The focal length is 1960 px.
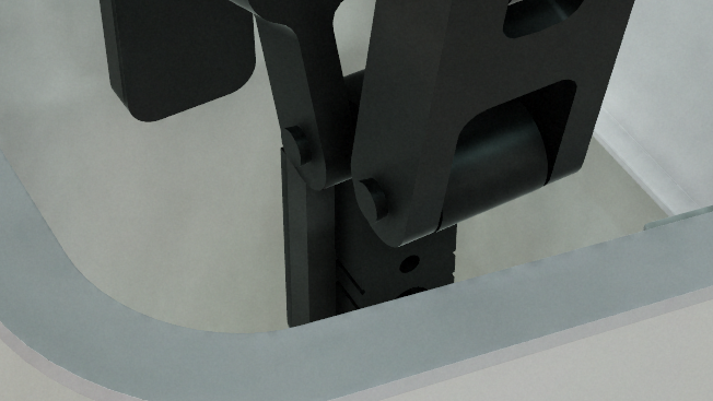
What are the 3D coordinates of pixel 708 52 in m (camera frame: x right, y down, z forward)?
(0.050, -0.021, 0.278)

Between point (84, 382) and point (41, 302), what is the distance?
1.2cm

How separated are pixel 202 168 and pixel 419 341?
16.7cm

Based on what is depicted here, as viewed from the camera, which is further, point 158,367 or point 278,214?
point 278,214

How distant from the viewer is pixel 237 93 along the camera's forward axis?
367 mm

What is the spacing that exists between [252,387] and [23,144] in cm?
15.5

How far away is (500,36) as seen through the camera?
7.63 inches

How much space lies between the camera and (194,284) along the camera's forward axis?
39.4 centimetres

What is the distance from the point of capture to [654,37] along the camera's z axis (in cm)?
28.6

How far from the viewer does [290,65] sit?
0.750ft

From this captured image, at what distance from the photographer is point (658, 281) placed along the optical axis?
0.227 m

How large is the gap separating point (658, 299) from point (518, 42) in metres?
0.044

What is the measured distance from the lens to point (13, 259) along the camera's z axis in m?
0.214

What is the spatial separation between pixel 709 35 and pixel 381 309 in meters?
0.085

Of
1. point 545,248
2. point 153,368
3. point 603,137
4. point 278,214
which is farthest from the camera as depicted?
point 278,214

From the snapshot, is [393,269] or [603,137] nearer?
[393,269]

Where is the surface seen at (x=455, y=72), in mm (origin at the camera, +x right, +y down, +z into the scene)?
(10, -13, 195)

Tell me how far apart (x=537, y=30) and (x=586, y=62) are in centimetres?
1.2

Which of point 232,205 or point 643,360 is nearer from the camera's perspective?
point 643,360

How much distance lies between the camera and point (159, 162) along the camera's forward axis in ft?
1.208

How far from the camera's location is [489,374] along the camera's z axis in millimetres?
218

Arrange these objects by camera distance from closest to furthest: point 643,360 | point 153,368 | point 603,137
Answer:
point 153,368, point 643,360, point 603,137

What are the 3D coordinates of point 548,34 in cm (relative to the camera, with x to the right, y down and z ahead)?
(1.9, -1.7, 19.8)
